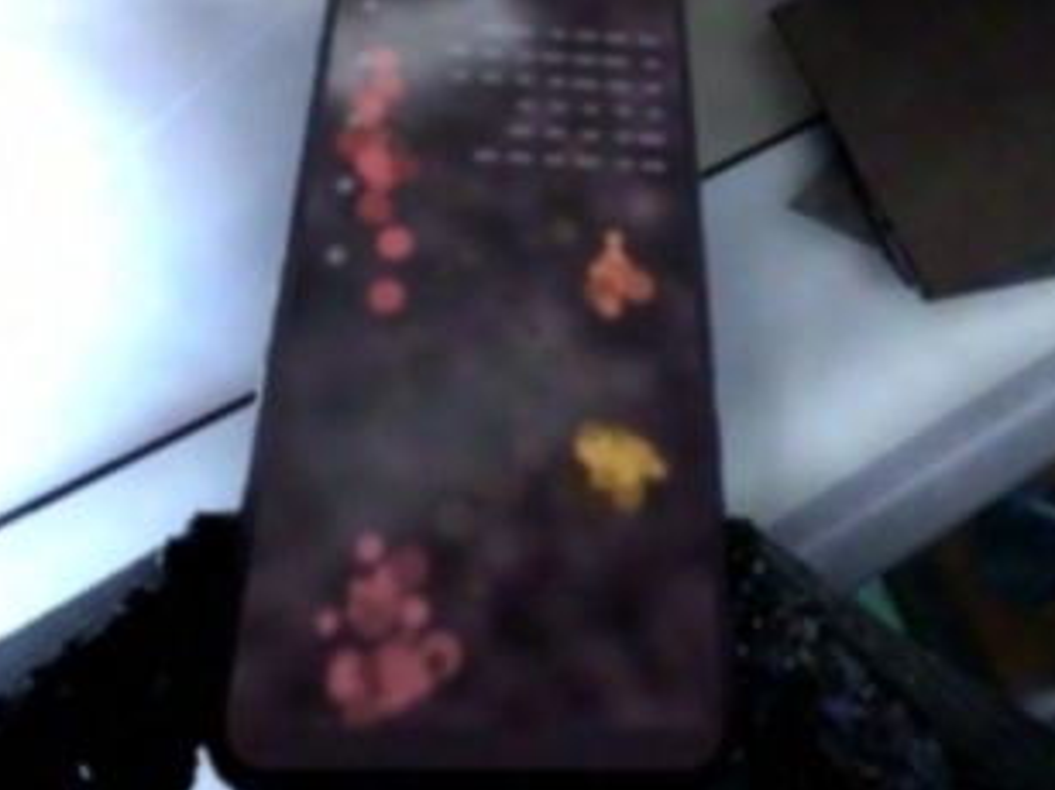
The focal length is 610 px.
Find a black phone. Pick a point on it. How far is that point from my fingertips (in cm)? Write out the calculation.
Where the fingertips would meet: at (487, 549), depth ≈ 9.8 cm
Black phone: at (441, 321), depth ≈ 10.4 cm
Forward = object depth - fingertip depth = 10.4 - 9.8 = 0.6 cm
Right of the fingertips ≈ -0.8 cm
Down from the fingertips ≈ -3.6 cm
Distance = sqrt(forward^2 + right^2 + down^2) = sqrt(0.6^2 + (-0.8)^2 + (-3.6)^2) = 3.7 cm
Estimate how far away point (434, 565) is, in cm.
9.1
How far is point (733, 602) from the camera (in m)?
0.09
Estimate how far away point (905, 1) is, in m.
0.15
